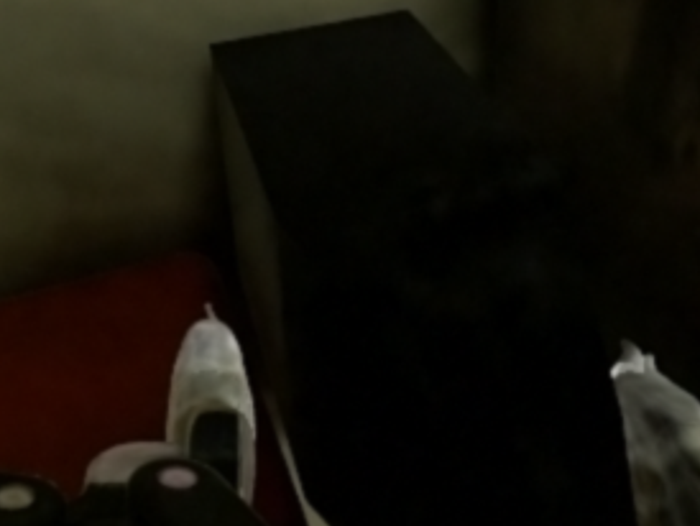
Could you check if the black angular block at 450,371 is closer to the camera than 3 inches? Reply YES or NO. NO
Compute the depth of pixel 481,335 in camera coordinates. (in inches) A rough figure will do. Maybe 6 inches.
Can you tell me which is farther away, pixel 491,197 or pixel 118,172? Probably pixel 118,172.
